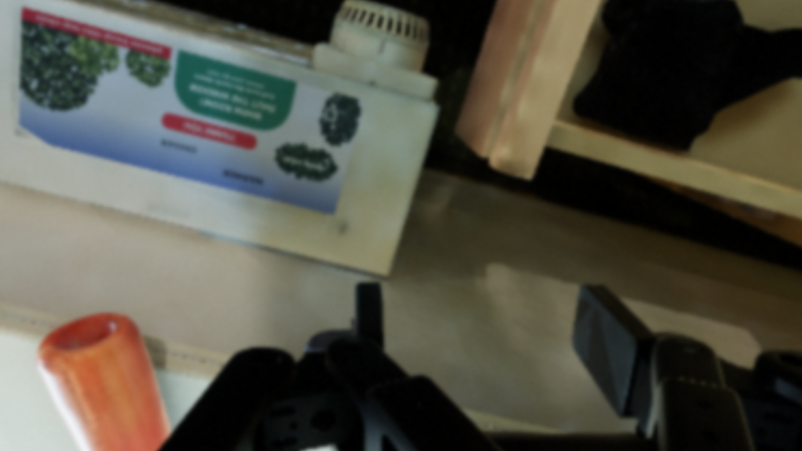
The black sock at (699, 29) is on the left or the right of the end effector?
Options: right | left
right
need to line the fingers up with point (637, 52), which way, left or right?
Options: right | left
right
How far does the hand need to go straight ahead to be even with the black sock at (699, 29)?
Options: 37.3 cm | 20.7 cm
20.7 cm
